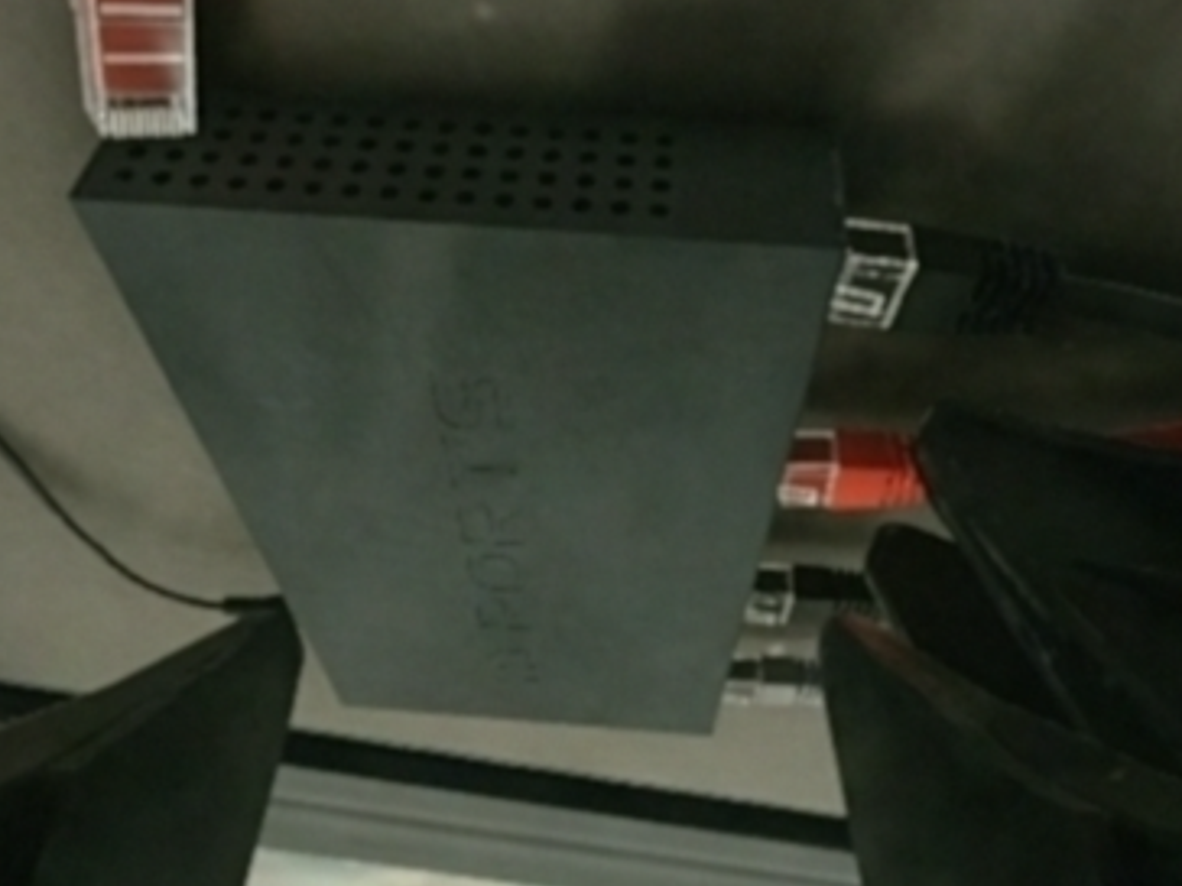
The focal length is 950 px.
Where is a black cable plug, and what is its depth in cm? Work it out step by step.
Position in the image: (904, 277)
Edge pixels: (941, 334), (958, 230)
Size in the image = √((958 − 941)² + (334 − 230)²) = 105 px
True size ≈ 1.4 cm
Depth = focal length × true size / size in the image = 950 × 1.4 / 105 = 12.7 cm
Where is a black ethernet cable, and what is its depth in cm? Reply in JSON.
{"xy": [1151, 309], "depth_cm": 13.5}
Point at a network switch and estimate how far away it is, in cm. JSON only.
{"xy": [579, 459], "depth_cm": 15.7}
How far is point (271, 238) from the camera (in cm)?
12.4
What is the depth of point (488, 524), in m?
0.175
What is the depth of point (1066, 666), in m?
0.131
